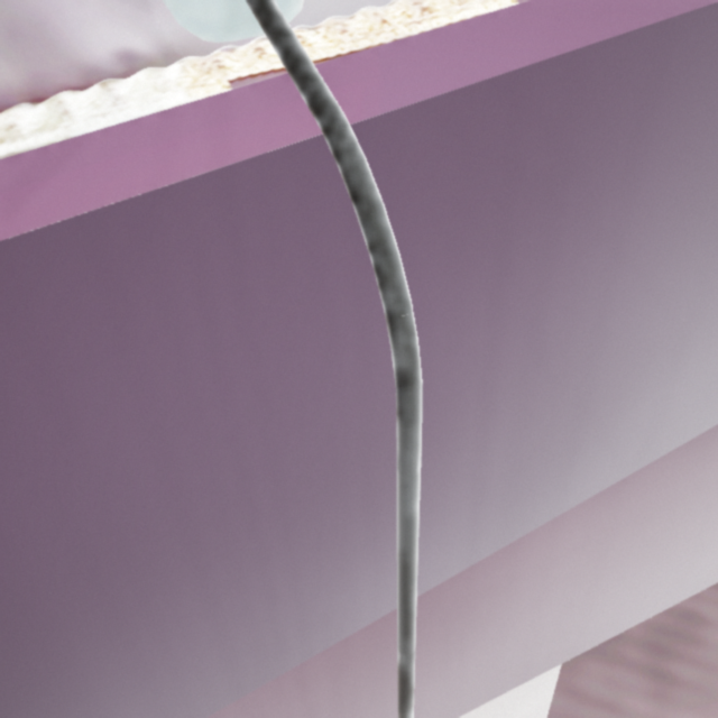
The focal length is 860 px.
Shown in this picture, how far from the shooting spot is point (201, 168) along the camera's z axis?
0.872ft

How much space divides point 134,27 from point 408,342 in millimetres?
160

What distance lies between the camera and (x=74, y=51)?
0.28 meters

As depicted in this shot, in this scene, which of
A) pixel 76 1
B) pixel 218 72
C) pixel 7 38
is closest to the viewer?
pixel 218 72

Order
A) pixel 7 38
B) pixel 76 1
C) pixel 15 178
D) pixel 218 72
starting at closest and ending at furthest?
pixel 15 178 < pixel 218 72 < pixel 7 38 < pixel 76 1

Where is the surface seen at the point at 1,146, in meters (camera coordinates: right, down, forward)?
(-0.096, -0.057, 0.233)

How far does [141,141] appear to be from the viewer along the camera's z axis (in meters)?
0.25

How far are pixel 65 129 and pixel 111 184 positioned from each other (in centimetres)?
2.1

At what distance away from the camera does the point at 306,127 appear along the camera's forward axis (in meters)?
0.28

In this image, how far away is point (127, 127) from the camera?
24.5 cm

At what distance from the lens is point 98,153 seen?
0.804 feet

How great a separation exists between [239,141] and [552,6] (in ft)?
0.40

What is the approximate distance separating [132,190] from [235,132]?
0.117 ft

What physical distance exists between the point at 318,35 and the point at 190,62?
42mm

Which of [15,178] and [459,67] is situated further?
[459,67]

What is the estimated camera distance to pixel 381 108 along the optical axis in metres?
0.29

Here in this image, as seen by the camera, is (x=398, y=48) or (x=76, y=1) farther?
(x=76, y=1)

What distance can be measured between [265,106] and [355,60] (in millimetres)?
33

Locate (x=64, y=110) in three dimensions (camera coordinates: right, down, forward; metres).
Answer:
(-0.084, -0.071, 0.246)

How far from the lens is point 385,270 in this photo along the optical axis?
202 mm

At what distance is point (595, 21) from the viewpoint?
317mm

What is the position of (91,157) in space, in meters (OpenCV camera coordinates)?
(-0.076, -0.057, 0.245)

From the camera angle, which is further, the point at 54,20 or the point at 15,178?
the point at 54,20
